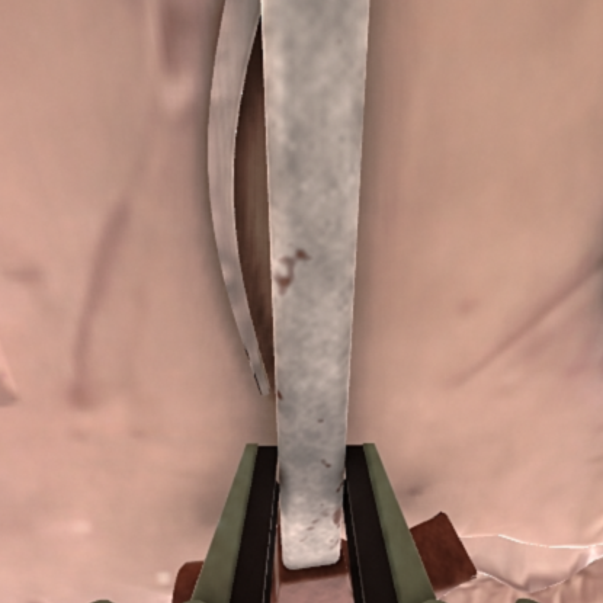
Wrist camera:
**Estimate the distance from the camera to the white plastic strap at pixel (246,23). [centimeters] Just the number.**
8.0

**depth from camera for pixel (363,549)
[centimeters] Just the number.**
8.9

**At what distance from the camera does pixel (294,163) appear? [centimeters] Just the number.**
7.5

